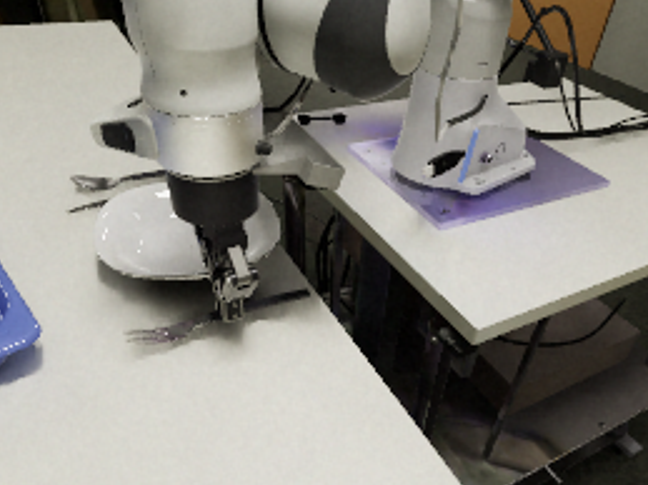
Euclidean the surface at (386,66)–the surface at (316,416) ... 29.5 cm
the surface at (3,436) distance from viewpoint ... 44.0 cm
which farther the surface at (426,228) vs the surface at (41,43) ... the surface at (41,43)
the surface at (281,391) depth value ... 48.8 cm
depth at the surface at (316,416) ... 46.4 cm
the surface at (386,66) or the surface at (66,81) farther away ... the surface at (66,81)
